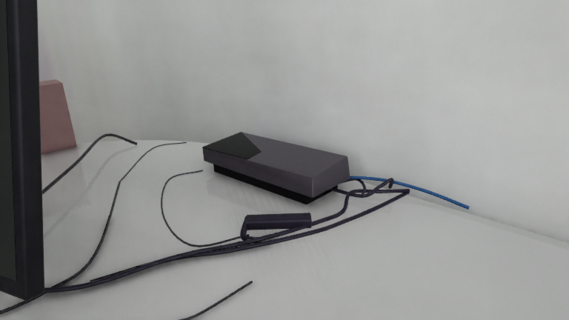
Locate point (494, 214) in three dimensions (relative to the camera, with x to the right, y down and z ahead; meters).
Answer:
(0.315, 0.082, 0.621)

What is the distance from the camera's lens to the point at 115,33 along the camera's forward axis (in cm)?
119.0

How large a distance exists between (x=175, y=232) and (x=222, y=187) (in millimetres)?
155

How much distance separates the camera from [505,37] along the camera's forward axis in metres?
0.541

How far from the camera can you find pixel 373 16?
0.653 meters

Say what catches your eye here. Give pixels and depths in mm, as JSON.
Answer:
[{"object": "black cables", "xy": [239, 248], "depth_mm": 549}, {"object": "power supply box", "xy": [282, 167], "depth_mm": 690}]

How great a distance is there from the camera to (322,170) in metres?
0.669

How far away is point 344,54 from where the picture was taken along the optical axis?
70.8cm

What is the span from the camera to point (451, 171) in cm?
64.5

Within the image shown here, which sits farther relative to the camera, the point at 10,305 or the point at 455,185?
the point at 455,185

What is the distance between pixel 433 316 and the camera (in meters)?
0.432

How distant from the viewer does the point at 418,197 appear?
0.697m

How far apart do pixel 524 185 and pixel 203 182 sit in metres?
0.517

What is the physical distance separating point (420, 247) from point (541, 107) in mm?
240

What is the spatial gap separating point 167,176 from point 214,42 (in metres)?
0.327

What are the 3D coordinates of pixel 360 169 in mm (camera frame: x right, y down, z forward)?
(139, 17, 760)

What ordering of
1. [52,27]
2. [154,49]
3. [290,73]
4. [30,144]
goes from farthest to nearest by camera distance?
[52,27], [154,49], [290,73], [30,144]

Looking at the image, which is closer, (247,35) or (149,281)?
(149,281)
